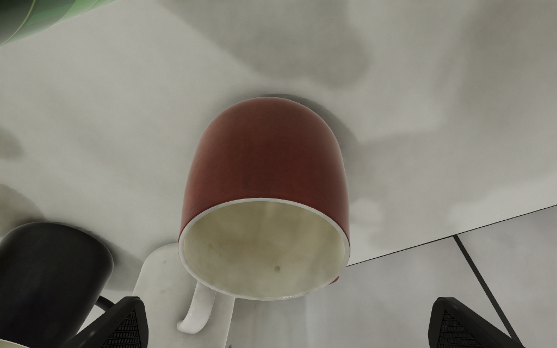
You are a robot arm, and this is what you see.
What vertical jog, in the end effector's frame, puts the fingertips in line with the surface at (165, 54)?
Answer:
You'd move 9.8 cm up.
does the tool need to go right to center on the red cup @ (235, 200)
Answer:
no
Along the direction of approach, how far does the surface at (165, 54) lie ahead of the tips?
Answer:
That'd be 9.1 cm.
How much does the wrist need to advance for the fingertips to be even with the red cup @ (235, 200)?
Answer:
Approx. 1.8 cm.
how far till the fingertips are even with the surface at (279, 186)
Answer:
2.2 cm more.
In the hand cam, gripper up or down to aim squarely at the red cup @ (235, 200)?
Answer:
Move the hand up.
